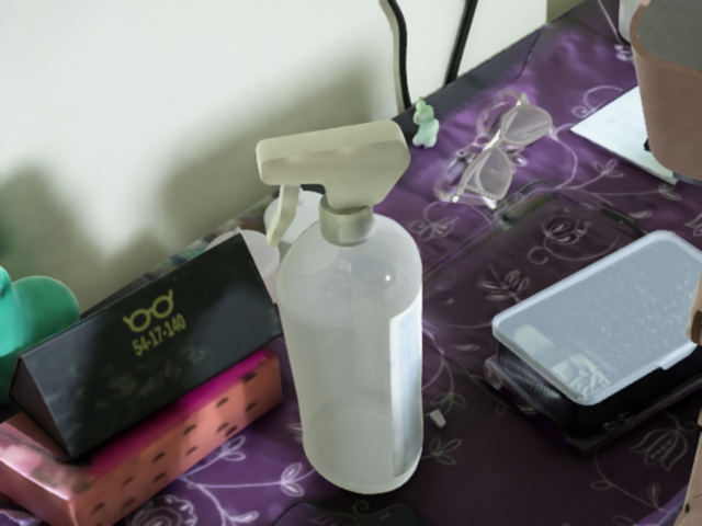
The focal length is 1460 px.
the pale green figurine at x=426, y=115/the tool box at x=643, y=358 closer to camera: the tool box
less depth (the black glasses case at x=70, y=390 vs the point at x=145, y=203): the black glasses case at x=70, y=390
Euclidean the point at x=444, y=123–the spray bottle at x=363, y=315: 430 mm
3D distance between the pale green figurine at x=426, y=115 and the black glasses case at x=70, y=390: 407 mm
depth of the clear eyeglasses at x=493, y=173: 1125 mm
